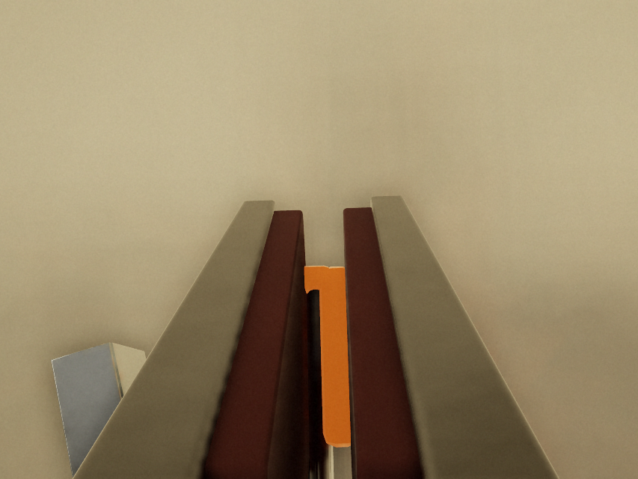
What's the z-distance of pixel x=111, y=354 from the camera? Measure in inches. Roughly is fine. About 3 inches
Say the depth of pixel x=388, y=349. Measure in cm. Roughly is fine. About 4 centimeters
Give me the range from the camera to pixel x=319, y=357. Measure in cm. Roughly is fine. About 7 centimeters
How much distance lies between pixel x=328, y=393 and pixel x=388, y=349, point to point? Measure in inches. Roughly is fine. About 1 inch
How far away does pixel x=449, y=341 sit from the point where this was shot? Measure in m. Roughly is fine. About 0.04 meters
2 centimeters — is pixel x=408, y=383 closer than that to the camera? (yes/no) No
